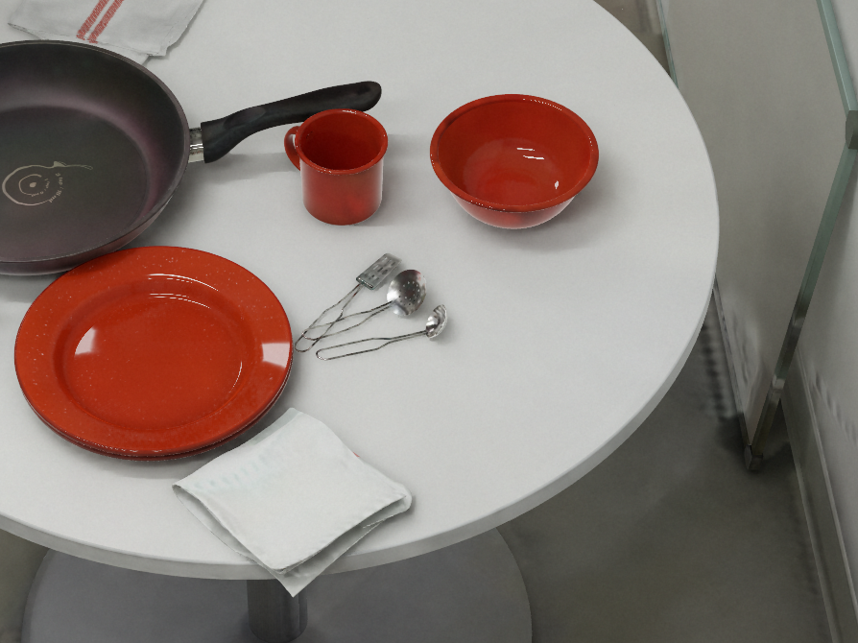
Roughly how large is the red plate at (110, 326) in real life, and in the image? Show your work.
True size ~ 25.8 cm
Edge pixels: (14, 350), (292, 350)
Size in pixels = 292 - 14 = 278 px
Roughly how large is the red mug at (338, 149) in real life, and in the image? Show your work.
True size ~ 11.5 cm
Edge pixels: (325, 110), (363, 220)
Size in pixels = sqrt((363 - 325)**2 + (220 - 110)**2) = 116 px
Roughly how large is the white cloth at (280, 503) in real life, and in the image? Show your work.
True size ~ 14.4 cm
Edge pixels: (226, 545), (350, 450)
Size in pixels = sqrt((350 - 226)**2 + (545 - 450)**2) = 156 px
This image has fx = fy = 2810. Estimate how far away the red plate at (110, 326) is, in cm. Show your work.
Distance from the camera = focal length * true size / size in pixels = 2810 * 25.8 / 278 = 260.8 cm
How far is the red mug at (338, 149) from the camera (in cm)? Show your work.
Distance from the camera = focal length * true size / size in pixels = 2810 * 11.5 / 116 = 278.6 cm
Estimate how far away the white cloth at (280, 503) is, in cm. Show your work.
Distance from the camera = focal length * true size / size in pixels = 2810 * 14.4 / 156 = 259.4 cm
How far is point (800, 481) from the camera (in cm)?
351.1
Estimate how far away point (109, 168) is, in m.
2.822
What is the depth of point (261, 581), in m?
3.212
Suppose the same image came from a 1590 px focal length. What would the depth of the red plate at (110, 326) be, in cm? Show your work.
Distance from the camera = focal length * true size / size in pixels = 1590 * 25.8 / 278 = 147.6 cm
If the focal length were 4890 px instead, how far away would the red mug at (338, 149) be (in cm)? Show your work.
Distance from the camera = focal length * true size / size in pixels = 4890 * 11.5 / 116 = 484.8 cm
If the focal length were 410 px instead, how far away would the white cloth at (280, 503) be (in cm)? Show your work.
Distance from the camera = focal length * true size / size in pixels = 410 * 14.4 / 156 = 37.8 cm
